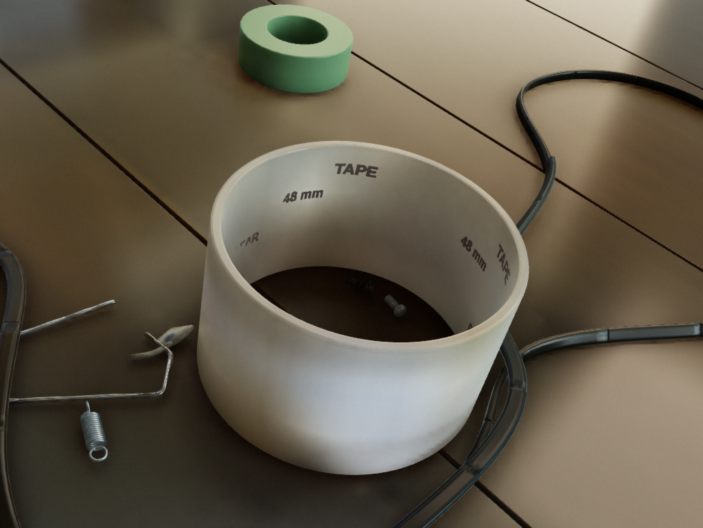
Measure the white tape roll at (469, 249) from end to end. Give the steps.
Real size ~ 10.0 cm
Opposite edges: (346, 474), (379, 145)
Size in pixels = sqrt((379 - 346)**2 + (474 - 145)**2) = 331 px
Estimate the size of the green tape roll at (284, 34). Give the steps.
Real size ~ 5.0 cm
Opposite edges: (239, 39), (350, 58)
Size in pixels = sqrt((350 - 239)**2 + (58 - 39)**2) = 113 px
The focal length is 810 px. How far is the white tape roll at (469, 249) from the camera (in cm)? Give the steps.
Distance from the camera = focal length * real size / size in pixels = 810 * 10.0 / 331 = 24.5 cm
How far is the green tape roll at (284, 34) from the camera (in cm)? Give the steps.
Distance from the camera = focal length * real size / size in pixels = 810 * 5.0 / 113 = 35.8 cm
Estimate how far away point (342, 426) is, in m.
0.20
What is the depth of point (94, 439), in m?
0.21
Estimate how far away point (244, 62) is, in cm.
36.5
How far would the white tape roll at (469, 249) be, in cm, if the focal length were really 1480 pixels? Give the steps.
Distance from the camera = focal length * real size / size in pixels = 1480 * 10.0 / 331 = 44.7 cm
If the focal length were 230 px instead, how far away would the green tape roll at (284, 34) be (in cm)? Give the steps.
Distance from the camera = focal length * real size / size in pixels = 230 * 5.0 / 113 = 10.2 cm
